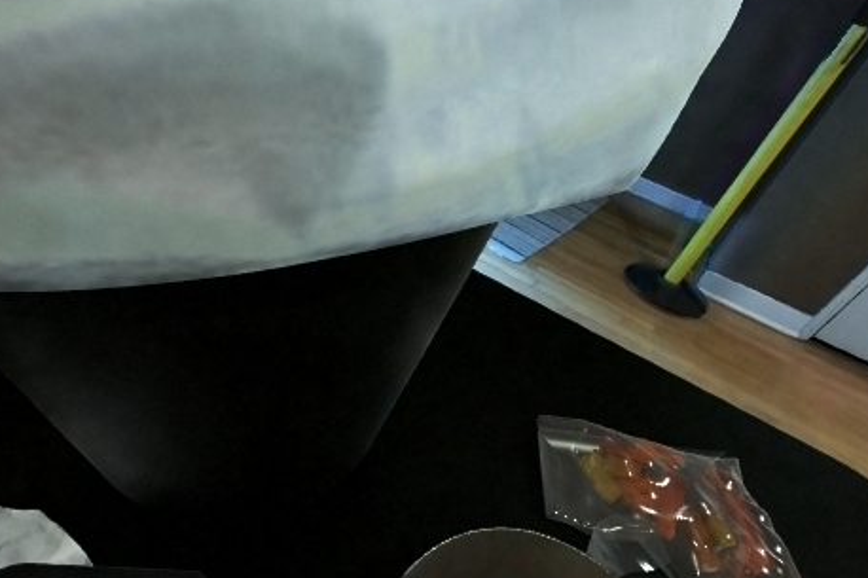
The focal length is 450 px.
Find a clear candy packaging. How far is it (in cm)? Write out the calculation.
Location: (639, 493)
Endpoints: (542, 485), (780, 539)
Size in pixels = sqrt((780 - 542)^2 + (539 - 485)^2) = 244 px
True size ≈ 12.7 cm
Distance from the camera = focal length * true size / size in pixels = 450 * 12.7 / 244 = 23.4 cm
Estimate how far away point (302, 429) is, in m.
0.162
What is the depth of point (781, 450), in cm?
33.5
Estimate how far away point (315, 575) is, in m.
0.213
